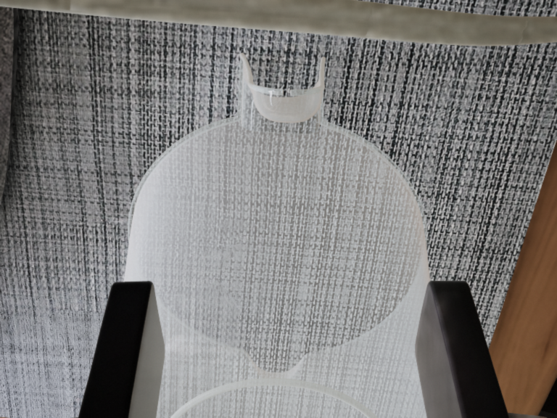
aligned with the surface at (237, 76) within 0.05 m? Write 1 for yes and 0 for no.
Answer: 1
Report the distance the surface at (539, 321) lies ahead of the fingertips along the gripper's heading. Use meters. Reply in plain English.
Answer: Depth-wise, along the approach, the surface at (539, 321) lies in front of the fingers by 0.121 m.
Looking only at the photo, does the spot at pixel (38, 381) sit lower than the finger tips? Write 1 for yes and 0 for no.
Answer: 1.
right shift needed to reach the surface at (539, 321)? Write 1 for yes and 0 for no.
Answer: 1
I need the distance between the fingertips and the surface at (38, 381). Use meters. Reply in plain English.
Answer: The surface at (38, 381) lies roughly 0.257 m from the fingertips.
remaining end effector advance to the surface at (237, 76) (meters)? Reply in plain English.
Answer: Ignoring sideways offset, the surface at (237, 76) is ahead of the fingertips along the gripper's pointing direction by 0.145 m.
